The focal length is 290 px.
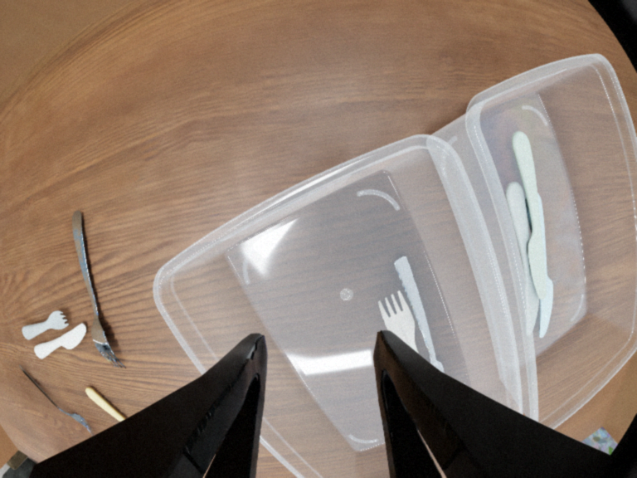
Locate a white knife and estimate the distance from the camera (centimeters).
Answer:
[46, 348], 25.7 centimeters

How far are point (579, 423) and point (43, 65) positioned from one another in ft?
3.399

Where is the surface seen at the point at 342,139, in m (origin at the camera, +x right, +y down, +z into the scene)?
(0.019, -0.081, 0.224)

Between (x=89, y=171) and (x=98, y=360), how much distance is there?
0.755 ft

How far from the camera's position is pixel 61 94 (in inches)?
8.17

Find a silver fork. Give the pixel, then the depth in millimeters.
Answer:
(100,345), 242 millimeters

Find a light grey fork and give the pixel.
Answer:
(60, 323)

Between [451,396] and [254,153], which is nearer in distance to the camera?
[451,396]

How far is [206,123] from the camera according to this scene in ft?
0.724

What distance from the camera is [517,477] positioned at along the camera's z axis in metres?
0.022

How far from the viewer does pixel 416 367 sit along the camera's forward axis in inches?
2.43

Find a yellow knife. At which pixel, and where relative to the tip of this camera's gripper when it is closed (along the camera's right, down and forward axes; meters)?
(90,392), offset (-0.312, 0.173, 0.172)

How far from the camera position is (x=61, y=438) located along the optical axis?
0.310 m

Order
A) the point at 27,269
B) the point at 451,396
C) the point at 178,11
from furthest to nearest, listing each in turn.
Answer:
1. the point at 27,269
2. the point at 178,11
3. the point at 451,396

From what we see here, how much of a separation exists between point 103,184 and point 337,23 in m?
0.269

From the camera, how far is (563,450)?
0.076 ft

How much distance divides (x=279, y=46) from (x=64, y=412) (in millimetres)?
595

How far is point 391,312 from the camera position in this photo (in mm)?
241

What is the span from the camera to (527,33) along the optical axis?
0.652ft

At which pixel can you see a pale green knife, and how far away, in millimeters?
(528, 170), 208 millimeters

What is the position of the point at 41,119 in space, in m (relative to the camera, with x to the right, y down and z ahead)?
(-0.337, -0.145, 0.211)

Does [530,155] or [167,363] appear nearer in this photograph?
[530,155]
